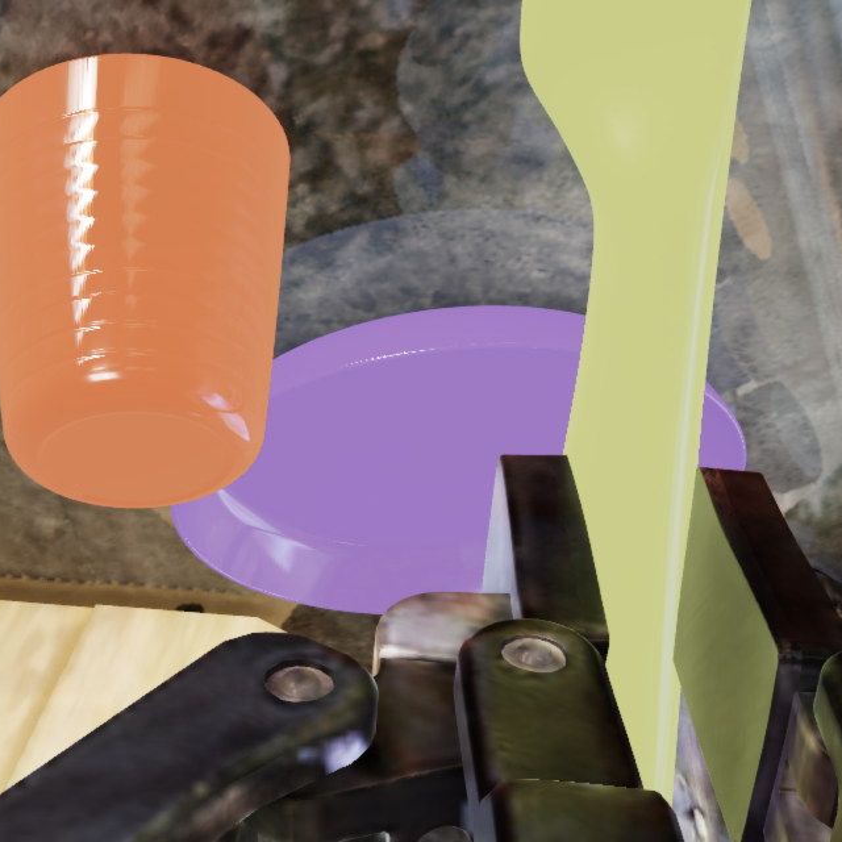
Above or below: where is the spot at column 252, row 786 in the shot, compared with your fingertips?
Below.
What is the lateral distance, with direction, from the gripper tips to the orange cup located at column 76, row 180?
Left by 90 mm.
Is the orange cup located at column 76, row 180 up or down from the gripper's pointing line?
Down.
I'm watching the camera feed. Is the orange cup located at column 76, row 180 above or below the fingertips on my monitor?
Above.
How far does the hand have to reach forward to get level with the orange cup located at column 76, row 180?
190 mm.
